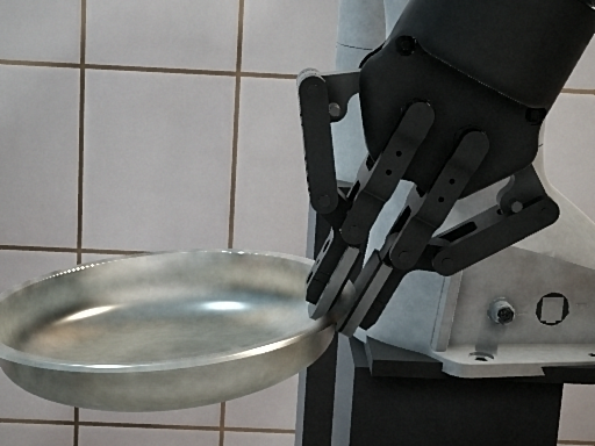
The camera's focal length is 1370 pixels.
estimated depth of the silver metal plate @ (x=59, y=346) ... 0.64m
camera depth of the spot at (x=165, y=414) ... 1.92m
depth of the spot at (x=47, y=42) ... 1.79m
camera range to the spot at (x=126, y=86) ... 1.80m
the spot at (x=165, y=414) / the silver metal plate @ (x=59, y=346) distance ... 1.30m
